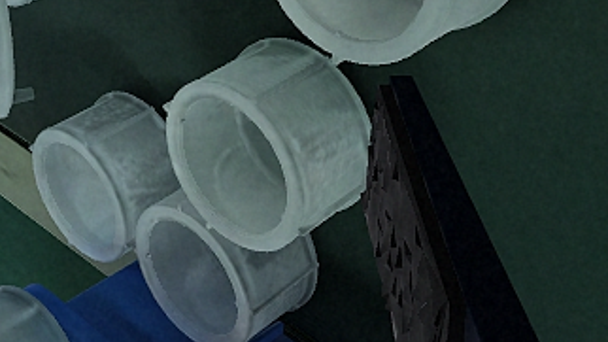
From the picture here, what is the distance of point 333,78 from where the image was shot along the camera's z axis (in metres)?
0.31

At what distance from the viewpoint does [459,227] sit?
123 mm

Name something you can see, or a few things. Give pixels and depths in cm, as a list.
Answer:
- white plastic cup (246, 153): 35.7 cm

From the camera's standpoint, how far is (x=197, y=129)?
0.34 m

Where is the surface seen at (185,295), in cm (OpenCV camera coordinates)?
(-4.9, 5.1, 38.9)

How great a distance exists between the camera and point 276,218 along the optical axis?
0.34 metres

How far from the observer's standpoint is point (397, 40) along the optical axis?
244 millimetres

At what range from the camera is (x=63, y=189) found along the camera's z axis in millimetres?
419

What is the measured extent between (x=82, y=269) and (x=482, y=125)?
0.942 feet

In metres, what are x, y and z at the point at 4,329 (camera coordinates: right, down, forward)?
(-0.114, 0.060, 0.353)

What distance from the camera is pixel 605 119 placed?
0.872 feet

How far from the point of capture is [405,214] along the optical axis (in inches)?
5.24

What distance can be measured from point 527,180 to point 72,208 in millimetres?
215
